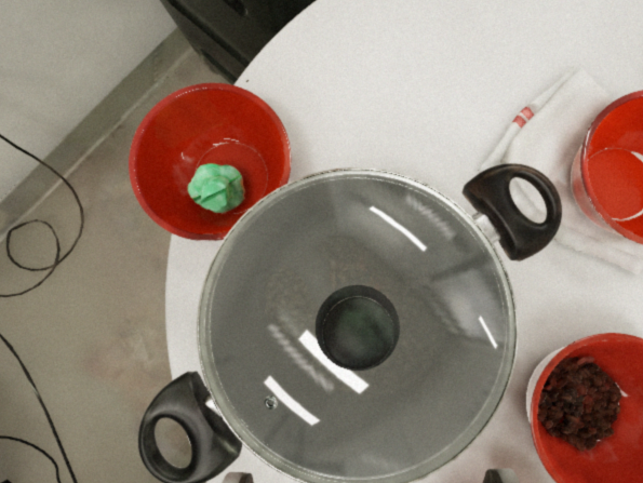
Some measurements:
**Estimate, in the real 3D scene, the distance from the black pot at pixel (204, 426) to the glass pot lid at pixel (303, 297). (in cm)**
13.3 centimetres.

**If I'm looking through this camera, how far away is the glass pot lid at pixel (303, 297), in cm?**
21.4 centimetres.

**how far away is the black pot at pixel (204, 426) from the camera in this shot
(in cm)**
23.7 centimetres.

